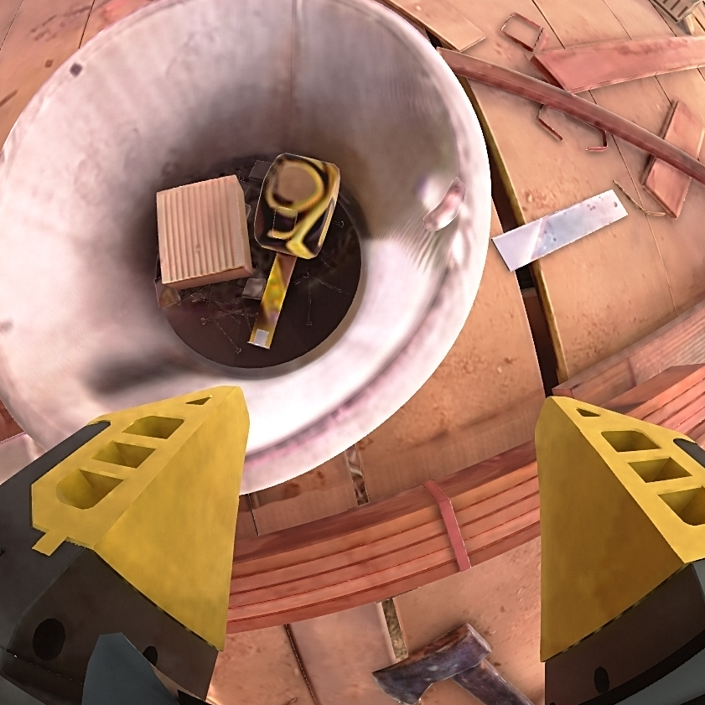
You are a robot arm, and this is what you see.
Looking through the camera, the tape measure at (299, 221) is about 28.7 cm away.
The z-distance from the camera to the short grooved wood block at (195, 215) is 29.0 cm.
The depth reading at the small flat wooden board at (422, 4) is 40.5 cm.
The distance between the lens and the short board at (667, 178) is 40.3 cm.
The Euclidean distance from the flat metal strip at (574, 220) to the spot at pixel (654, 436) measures 40.5 cm.
